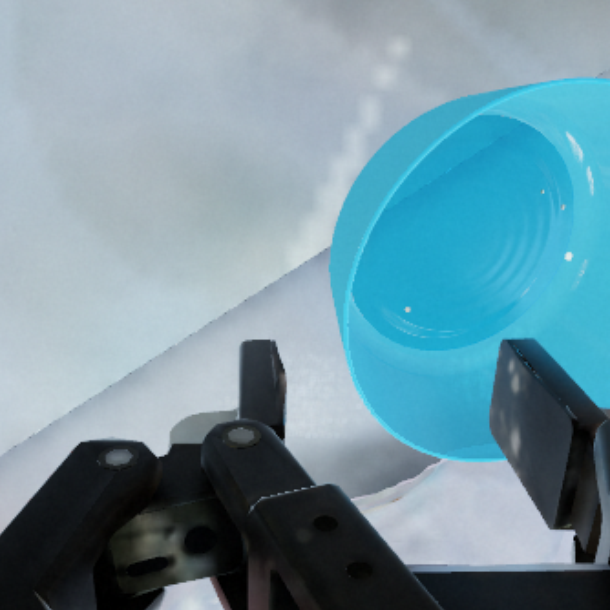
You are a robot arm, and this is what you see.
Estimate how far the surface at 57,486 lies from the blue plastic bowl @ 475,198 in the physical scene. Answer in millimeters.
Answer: around 204 millimetres
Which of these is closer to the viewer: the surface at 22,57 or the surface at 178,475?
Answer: the surface at 178,475
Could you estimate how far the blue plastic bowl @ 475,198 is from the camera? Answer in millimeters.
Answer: around 280 millimetres
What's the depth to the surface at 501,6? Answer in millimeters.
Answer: around 262 millimetres
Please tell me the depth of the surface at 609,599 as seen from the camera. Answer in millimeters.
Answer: around 95 millimetres
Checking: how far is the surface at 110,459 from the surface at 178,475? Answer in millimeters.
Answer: around 12 millimetres
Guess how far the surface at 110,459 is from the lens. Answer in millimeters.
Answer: around 113 millimetres
